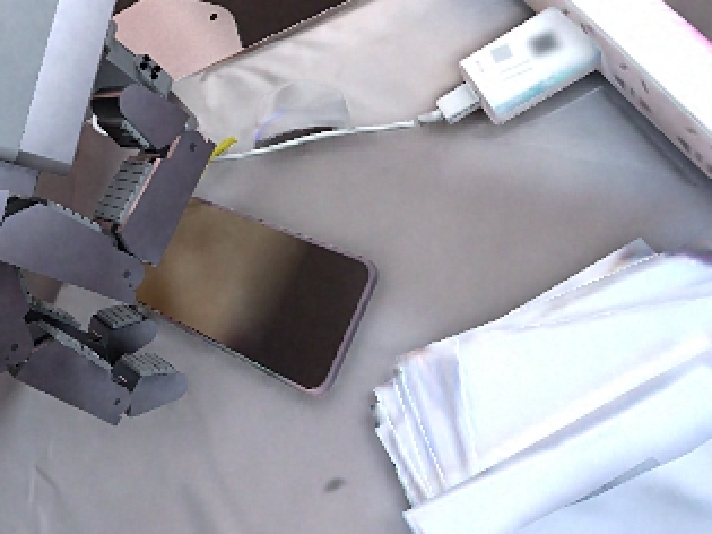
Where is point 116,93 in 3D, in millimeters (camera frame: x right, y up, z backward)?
(-82, 59, -191)

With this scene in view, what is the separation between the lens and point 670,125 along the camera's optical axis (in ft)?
0.981

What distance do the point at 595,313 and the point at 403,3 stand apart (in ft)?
0.732

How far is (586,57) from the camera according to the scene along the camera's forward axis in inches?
12.25

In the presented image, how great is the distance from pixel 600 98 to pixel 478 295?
121mm

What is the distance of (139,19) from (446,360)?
0.828 m

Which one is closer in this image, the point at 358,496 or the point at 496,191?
the point at 358,496

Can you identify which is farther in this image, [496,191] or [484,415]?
[496,191]

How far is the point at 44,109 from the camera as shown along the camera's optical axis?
16.4cm

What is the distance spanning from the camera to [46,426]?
0.376m

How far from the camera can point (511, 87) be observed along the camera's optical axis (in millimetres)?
317

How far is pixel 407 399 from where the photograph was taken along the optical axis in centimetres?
29.9

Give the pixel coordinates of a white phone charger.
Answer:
(489,78)

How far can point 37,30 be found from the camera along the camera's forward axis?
15.7 cm

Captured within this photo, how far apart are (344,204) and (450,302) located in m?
0.084

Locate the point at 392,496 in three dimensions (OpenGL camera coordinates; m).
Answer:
(0.015, -0.110, -0.303)

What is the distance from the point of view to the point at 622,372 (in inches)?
10.70
